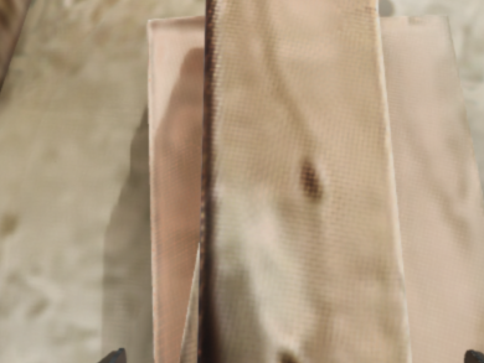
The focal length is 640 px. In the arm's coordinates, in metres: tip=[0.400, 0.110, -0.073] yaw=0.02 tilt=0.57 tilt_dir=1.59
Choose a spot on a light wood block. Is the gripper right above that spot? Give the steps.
Light wood block: at (267, 21)
Where the gripper would land: (290, 357)
Offset right in the picture ≈ -0.005 m
Offset up in the picture ≈ 0.081 m
Picture right, in the arm's axes = (cos(yaw), sin(yaw)) = (cos(0.02), sin(0.02)) = (1.000, 0.020)
Picture up, in the arm's axes = (-sin(yaw), cos(yaw)) = (-0.020, 1.000)
Move = offset right × picture right + offset up × picture up = -0.005 × (1.000, 0.020) + 0.081 × (-0.020, 1.000) = (-0.007, 0.081) m
New position = tip + move = (0.400, 0.110) + (-0.007, 0.081) = (0.393, 0.191) m
Distance to move = √((-0.007)² + 0.081²) = 0.081 m
Lined up (within 0.02 m)? 0.081 ≥ 0.02, so no
